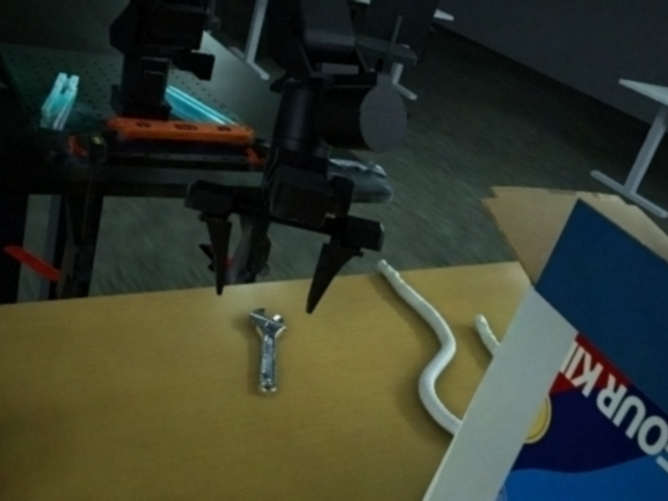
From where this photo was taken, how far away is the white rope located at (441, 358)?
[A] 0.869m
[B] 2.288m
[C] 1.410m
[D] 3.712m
A
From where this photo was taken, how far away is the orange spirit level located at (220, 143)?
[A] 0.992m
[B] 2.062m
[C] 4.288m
A
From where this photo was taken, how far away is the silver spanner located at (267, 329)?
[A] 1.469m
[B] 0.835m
B
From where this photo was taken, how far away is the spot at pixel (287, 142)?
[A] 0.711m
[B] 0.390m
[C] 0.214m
A
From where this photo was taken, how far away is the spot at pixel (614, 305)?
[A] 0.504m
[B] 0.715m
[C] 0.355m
A
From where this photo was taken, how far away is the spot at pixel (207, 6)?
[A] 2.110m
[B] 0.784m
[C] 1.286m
C
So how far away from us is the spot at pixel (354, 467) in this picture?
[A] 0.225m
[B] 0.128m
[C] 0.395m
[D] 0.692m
D
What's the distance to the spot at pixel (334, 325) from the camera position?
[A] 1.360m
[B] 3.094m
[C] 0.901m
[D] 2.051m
C
